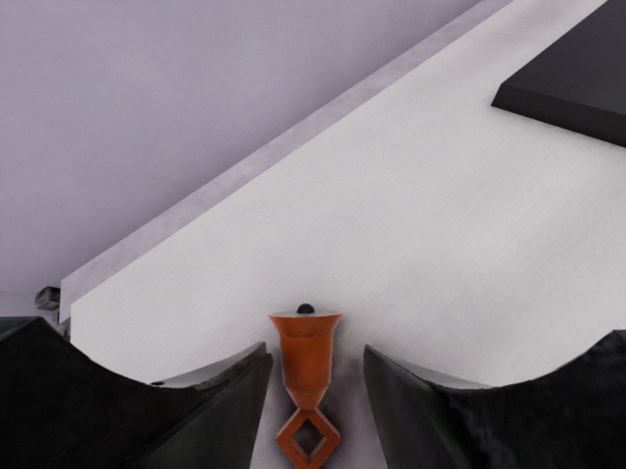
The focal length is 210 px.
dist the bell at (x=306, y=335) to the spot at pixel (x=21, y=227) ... 26.0 centimeters
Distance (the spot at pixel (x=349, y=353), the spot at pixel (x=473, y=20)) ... 44.5 centimeters
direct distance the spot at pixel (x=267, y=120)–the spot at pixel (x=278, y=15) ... 8.7 centimeters
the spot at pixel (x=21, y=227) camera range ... 17.9 centimeters
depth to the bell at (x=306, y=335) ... 11.0 centimeters
